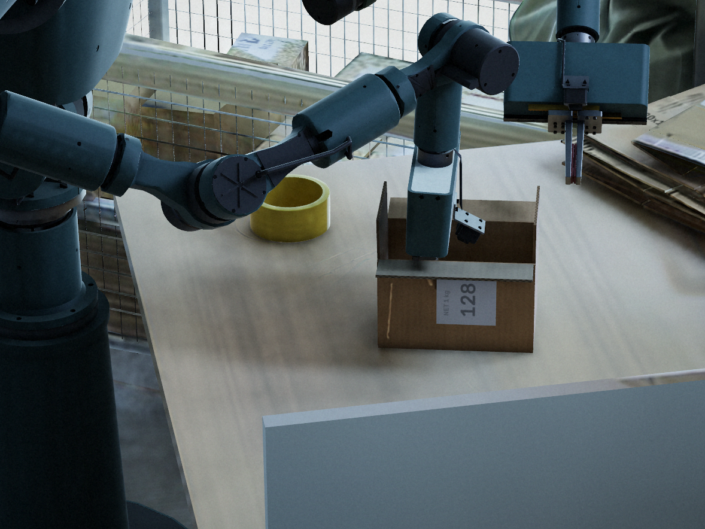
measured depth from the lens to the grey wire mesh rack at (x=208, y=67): 3.66 m
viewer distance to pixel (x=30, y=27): 2.56 m
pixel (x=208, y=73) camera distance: 3.67 m
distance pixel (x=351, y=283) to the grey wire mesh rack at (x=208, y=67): 0.88 m
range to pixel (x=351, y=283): 2.86 m
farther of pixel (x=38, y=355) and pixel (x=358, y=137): Pixel (x=38, y=355)
